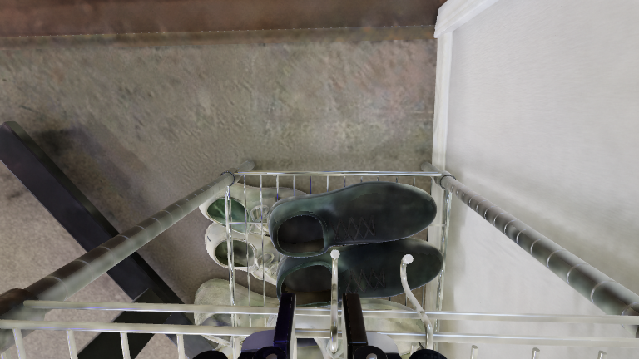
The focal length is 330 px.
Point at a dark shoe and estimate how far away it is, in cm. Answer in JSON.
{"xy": [386, 201], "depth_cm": 53.7}
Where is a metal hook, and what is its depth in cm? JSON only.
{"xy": [334, 309], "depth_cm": 17.8}
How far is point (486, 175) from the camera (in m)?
0.485
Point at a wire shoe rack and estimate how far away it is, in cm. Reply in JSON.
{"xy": [618, 305], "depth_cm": 20.8}
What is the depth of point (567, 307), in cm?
31.7
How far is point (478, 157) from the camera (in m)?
0.513
